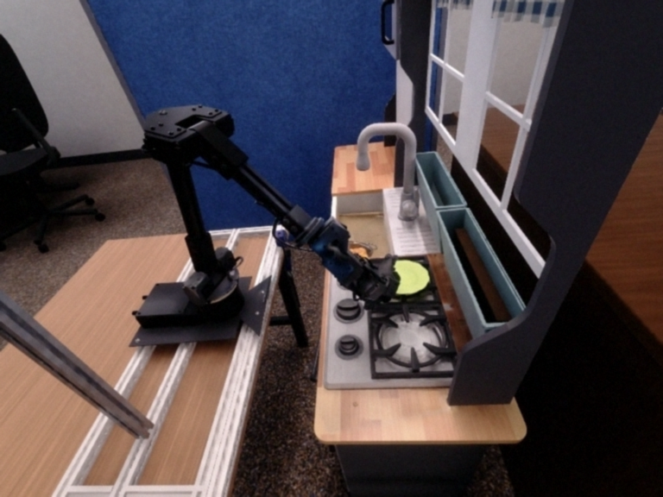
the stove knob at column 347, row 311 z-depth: 22.7 inches
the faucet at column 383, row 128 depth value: 27.4 inches
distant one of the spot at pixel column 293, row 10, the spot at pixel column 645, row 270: The spot at pixel column 293, row 10
